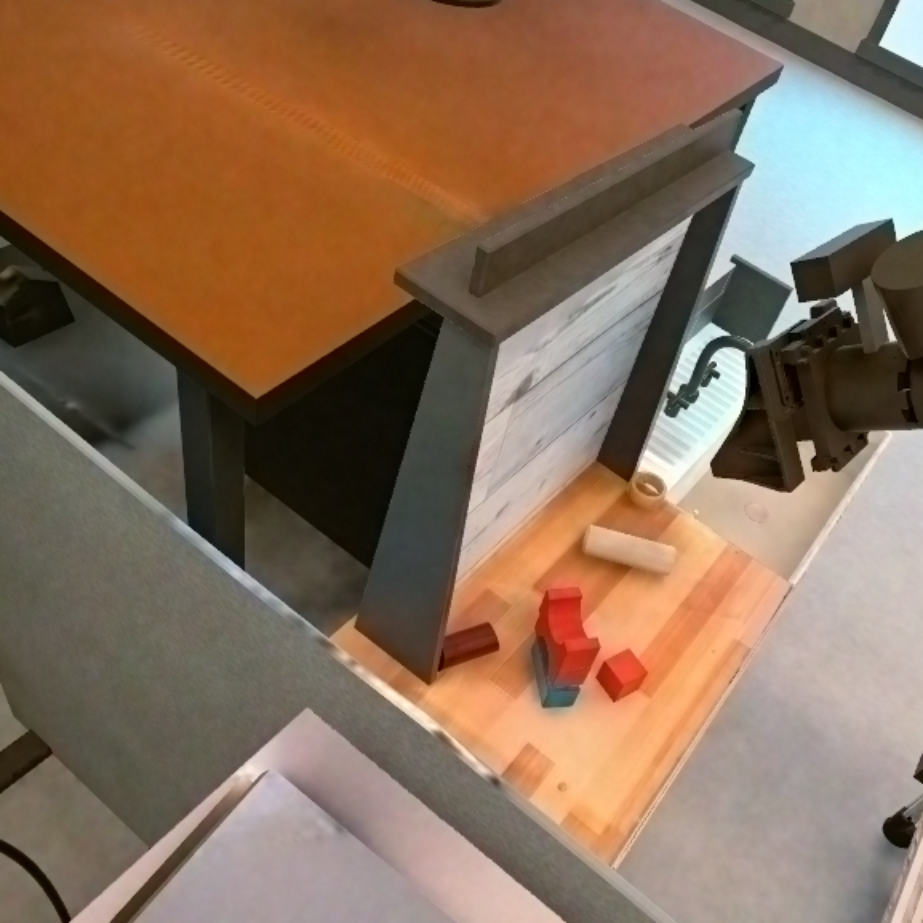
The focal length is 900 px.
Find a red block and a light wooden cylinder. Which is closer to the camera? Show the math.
Red block: at (554, 611), depth ≈ 73.8 cm
Light wooden cylinder: at (619, 551), depth ≈ 86.9 cm
Comparison: 73.8 < 86.9
Answer: red block
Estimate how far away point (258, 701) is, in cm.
64.1
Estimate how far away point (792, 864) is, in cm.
130.8
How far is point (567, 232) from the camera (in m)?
0.555
